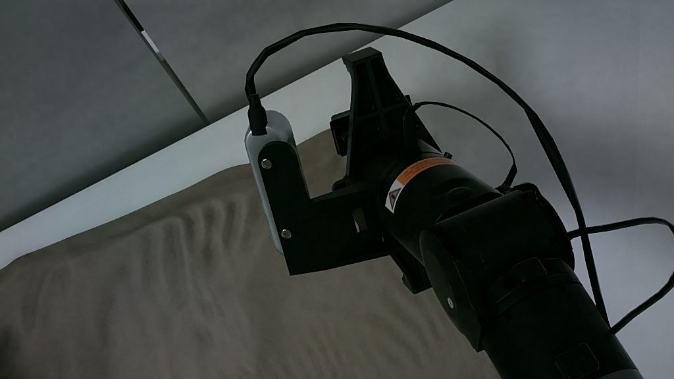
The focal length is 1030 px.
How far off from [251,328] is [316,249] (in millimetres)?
171

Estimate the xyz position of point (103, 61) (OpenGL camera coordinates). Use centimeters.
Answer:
(-13.5, 7.4, -59.7)

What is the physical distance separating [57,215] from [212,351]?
158mm

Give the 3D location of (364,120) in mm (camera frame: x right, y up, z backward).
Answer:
(17, 42, -637)

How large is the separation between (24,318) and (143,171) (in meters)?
0.140

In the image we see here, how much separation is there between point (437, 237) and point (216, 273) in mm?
281

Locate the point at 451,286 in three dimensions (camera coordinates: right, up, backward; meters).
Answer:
(0.055, -0.047, -0.500)

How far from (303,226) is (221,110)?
253 mm

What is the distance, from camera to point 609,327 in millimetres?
483

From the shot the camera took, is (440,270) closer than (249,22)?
Yes

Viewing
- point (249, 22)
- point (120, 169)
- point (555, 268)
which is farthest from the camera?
point (120, 169)

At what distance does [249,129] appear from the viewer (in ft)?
1.923

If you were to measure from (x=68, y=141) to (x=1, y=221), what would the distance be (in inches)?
5.42

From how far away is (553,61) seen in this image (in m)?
0.796

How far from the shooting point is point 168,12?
1.889ft

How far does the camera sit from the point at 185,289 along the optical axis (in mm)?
767

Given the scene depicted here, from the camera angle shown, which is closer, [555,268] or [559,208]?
[555,268]

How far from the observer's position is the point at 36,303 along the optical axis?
0.769 metres

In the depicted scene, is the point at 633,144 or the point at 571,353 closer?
the point at 571,353

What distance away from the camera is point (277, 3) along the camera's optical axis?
645 millimetres

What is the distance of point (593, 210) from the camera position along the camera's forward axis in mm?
780

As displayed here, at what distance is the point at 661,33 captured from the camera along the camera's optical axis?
0.797 metres

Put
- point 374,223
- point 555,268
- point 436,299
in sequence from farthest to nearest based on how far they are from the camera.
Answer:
point 436,299
point 374,223
point 555,268
